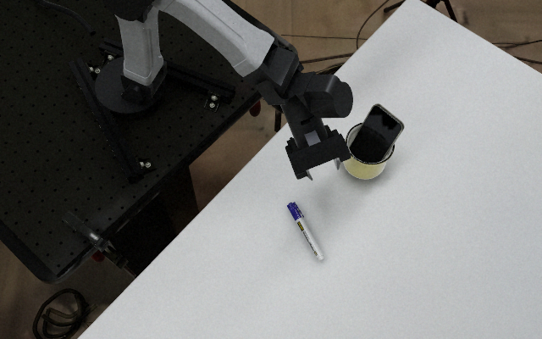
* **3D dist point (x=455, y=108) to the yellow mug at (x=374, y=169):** 0.276 meters.
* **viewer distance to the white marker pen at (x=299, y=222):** 1.144 meters.
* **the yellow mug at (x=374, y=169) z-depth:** 1.156 meters.
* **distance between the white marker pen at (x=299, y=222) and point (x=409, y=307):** 0.261 meters.
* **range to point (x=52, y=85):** 1.200 meters.
